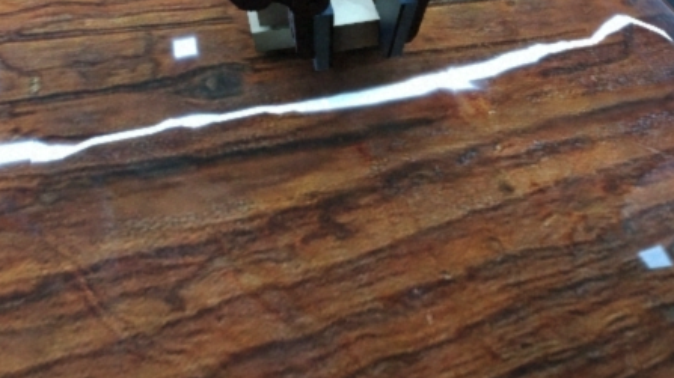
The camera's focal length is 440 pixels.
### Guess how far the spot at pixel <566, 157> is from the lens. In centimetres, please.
21.8 cm

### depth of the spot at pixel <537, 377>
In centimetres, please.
17.1 cm

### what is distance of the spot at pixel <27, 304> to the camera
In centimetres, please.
19.0 cm

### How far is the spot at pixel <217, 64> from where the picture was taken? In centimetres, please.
24.8 cm

